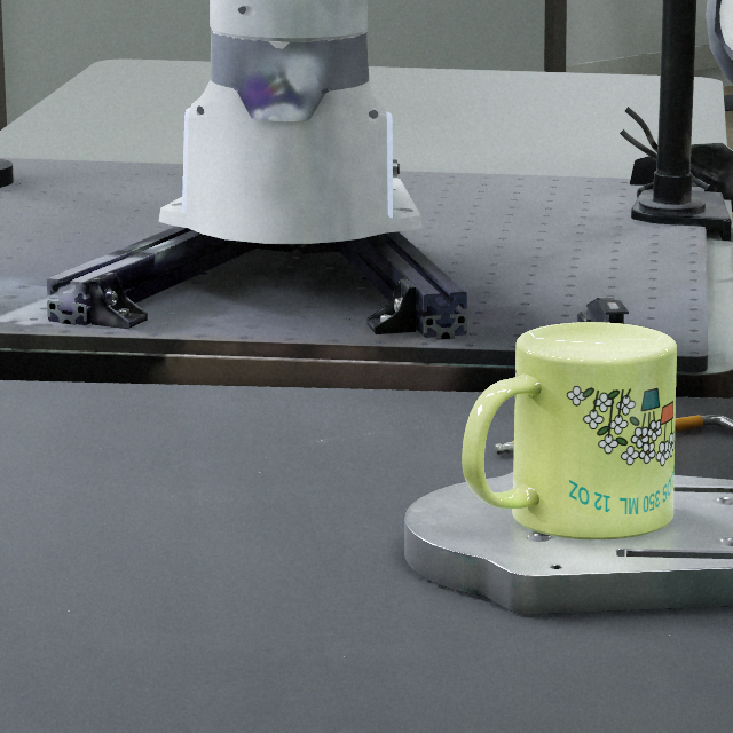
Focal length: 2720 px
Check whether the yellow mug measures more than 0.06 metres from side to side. yes
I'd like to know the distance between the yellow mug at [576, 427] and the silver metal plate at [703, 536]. Somewhere around 0.09 metres.
